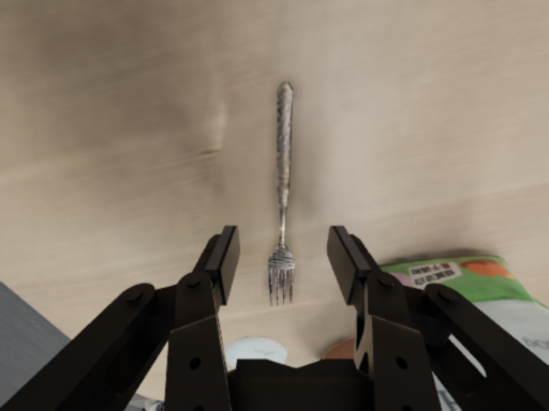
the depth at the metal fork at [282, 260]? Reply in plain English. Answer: Looking through the camera, the metal fork at [282, 260] is about 16.4 cm away.
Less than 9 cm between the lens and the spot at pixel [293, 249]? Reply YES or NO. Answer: NO
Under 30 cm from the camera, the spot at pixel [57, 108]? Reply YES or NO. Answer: YES
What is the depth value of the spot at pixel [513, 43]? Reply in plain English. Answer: From the viewpoint of this photo, the spot at pixel [513, 43] is 10.1 cm away.
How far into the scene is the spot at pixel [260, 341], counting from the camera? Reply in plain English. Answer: Measured from the camera, the spot at pixel [260, 341] is 21.8 cm away.
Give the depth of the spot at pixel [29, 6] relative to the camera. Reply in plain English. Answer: The distance from the camera to the spot at pixel [29, 6] is 9.5 cm.
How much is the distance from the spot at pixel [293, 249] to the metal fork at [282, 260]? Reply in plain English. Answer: distance from the spot at pixel [293, 249] to the metal fork at [282, 260] is roughly 1.3 cm
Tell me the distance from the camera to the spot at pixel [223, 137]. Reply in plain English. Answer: Seen from the camera, the spot at pixel [223, 137] lies at a depth of 12.2 cm.
